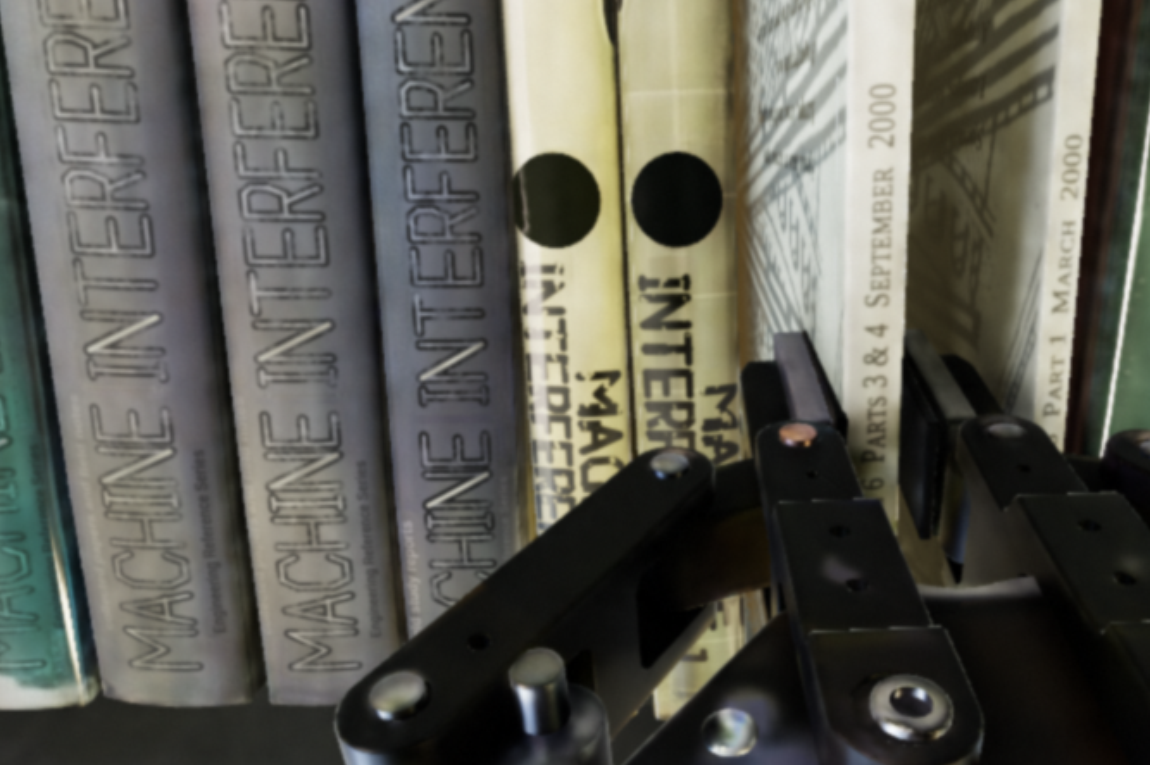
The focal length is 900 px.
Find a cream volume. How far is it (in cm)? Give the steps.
Pixel: (580, 416)
Opposite edges: (512, 170), (618, 164)
Span in pixels = √((618 − 512)² + (170 − 164)²) = 106 px
True span ≈ 2.7 cm
Distance = focal length × true span ÷ span in pixels = 900 × 2.7 ÷ 106 = 22.9 cm
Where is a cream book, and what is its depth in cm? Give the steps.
Pixel: (678, 383)
Opposite edges: (622, 137), (735, 134)
Span in pixels = √((735 − 622)² + (137 − 134)²) = 113 px
True span ≈ 2.9 cm
Distance = focal length × true span ÷ span in pixels = 900 × 2.9 ÷ 113 = 23.1 cm
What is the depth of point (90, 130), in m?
0.212
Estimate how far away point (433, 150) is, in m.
0.223
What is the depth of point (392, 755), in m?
0.080
